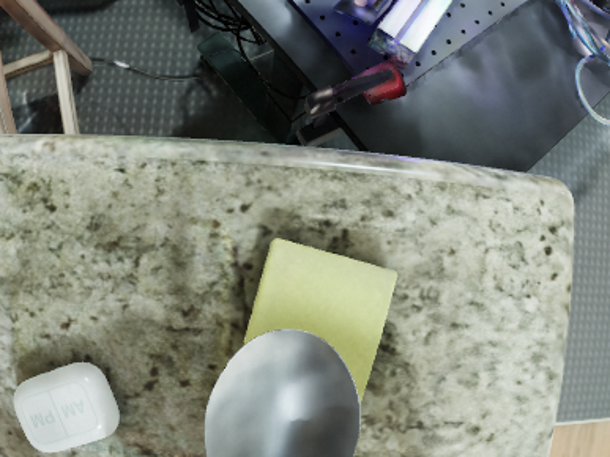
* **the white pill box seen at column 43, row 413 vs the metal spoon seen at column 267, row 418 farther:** The white pill box
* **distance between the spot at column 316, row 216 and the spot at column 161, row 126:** 42 inches
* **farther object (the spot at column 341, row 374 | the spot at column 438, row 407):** The spot at column 438, row 407
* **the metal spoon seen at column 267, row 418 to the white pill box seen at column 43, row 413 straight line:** 7 inches
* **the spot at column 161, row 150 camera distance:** 11 inches
